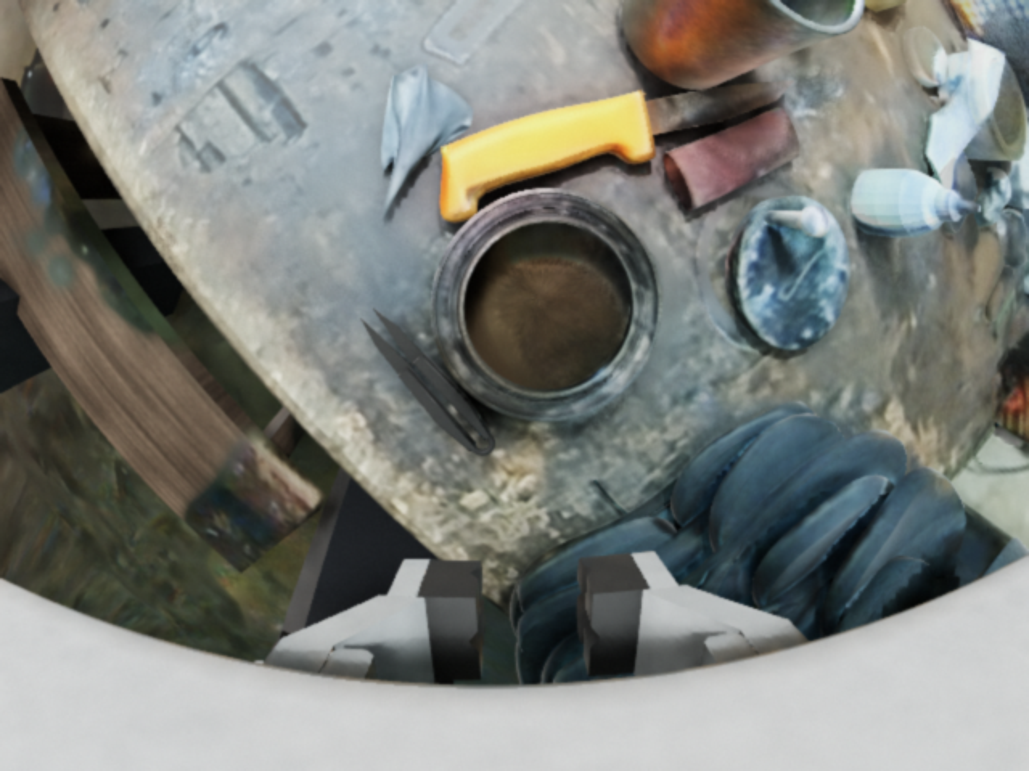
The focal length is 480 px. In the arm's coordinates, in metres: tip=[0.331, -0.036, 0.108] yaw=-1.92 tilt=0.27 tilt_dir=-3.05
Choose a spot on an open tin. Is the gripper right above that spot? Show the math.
Open tin: at (520, 289)
Going straight down, the gripper lands at: (480, 373)
Offset right in the image ≈ 0.024 m
Offset up in the image ≈ 0.033 m
Image right, in the arm's axes = (cos(yaw), sin(yaw)) = (cos(-1.92), sin(-1.92)) = (-0.342, -0.940)
Image up, in the arm's axes = (-sin(yaw), cos(yaw)) = (0.940, -0.342)
Move = offset right × image right + offset up × image up = 0.024 × (-0.342, -0.940) + 0.033 × (0.940, -0.342) = (0.023, -0.034) m
Goal = tip + move = (0.331, -0.036) + (0.023, -0.034) = (0.354, -0.070) m
Length of the move = √(0.023² + (-0.034)²) = 0.041 m
Lined up (within 0.02 m)? 0.041 ≥ 0.02, so no
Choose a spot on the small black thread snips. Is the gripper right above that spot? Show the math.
Small black thread snips: at (431, 407)
Going straight down, the gripper lands at: (480, 373)
Offset right in the image ≈ -0.026 m
Offset up in the image ≈ -0.029 m
Image right, in the arm's axes = (cos(yaw), sin(yaw)) = (cos(-1.92), sin(-1.92)) = (-0.342, -0.940)
Image up, in the arm's axes = (-sin(yaw), cos(yaw)) = (0.940, -0.342)
Move = offset right × image right + offset up × image up = -0.026 × (-0.342, -0.940) + (-0.029) × (0.940, -0.342) = (-0.018, 0.034) m
Goal = tip + move = (0.331, -0.036) + (-0.018, 0.034) = (0.313, -0.002) m
Length of the move = √((-0.018)² + 0.034²) = 0.038 m
Lined up (within 0.02 m)? 0.038 ≥ 0.02, so no
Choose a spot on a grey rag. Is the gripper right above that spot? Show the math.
Grey rag: at (415, 121)
Going straight down, the gripper lands at: (480, 373)
Offset right in the image ≈ -0.026 m
Offset up in the image ≈ 0.122 m
Image right, in the arm's axes = (cos(yaw), sin(yaw)) = (cos(-1.92), sin(-1.92)) = (-0.342, -0.940)
Image up, in the arm's axes = (-sin(yaw), cos(yaw)) = (0.940, -0.342)
Move = offset right × image right + offset up × image up = -0.026 × (-0.342, -0.940) + 0.122 × (0.940, -0.342) = (0.124, -0.017) m
Goal = tip + move = (0.331, -0.036) + (0.124, -0.017) = (0.455, -0.053) m
Length of the move = √(0.124² + (-0.017)²) = 0.125 m
Lined up (within 0.02 m)? 0.125 ≥ 0.02, so no
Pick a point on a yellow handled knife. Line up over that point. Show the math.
Yellow handled knife: at (516, 156)
Going straight down, the gripper lands at: (480, 373)
Offset right in the image ≈ 0.023 m
Offset up in the image ≈ 0.102 m
Image right, in the arm's axes = (cos(yaw), sin(yaw)) = (cos(-1.92), sin(-1.92)) = (-0.342, -0.940)
Image up, in the arm's axes = (-sin(yaw), cos(yaw)) = (0.940, -0.342)
Move = offset right × image right + offset up × image up = 0.023 × (-0.342, -0.940) + 0.102 × (0.940, -0.342) = (0.088, -0.057) m
Goal = tip + move = (0.331, -0.036) + (0.088, -0.057) = (0.419, -0.093) m
Length of the move = √(0.088² + (-0.057)²) = 0.105 m
Lined up already (within 0.02 m)? 0.105 ≥ 0.02, so no
